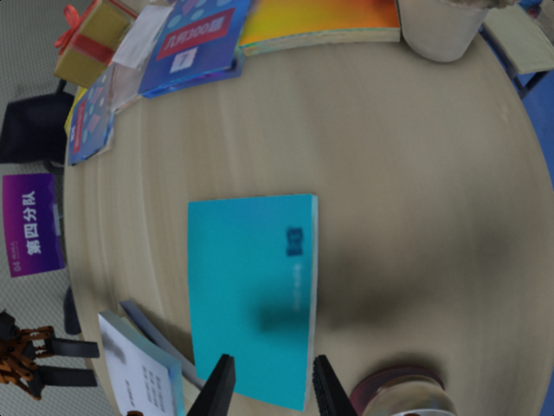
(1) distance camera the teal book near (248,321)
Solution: Approx. 7.3 inches
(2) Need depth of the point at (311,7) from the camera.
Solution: Approx. 7.1 inches
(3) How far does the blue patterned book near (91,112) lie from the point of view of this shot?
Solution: Approx. 13.8 inches
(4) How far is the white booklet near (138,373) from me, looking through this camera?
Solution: Approx. 7.4 inches
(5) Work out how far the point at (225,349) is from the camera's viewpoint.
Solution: Approx. 7.6 inches
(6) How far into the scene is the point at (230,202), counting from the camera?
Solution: Approx. 7.8 inches
